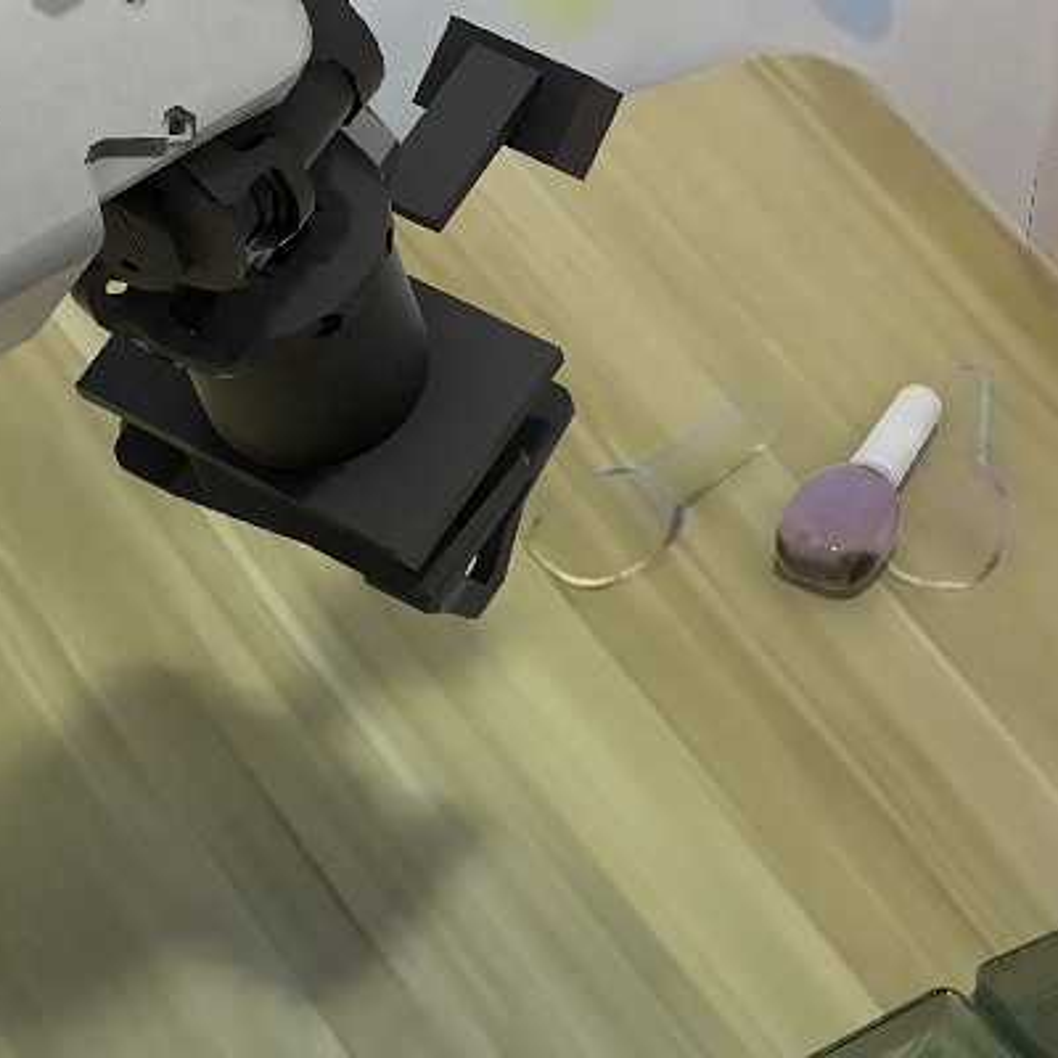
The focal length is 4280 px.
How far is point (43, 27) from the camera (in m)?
0.881
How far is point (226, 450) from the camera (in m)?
1.032
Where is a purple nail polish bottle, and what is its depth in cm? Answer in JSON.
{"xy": [839, 517], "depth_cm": 127.9}
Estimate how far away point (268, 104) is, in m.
0.900
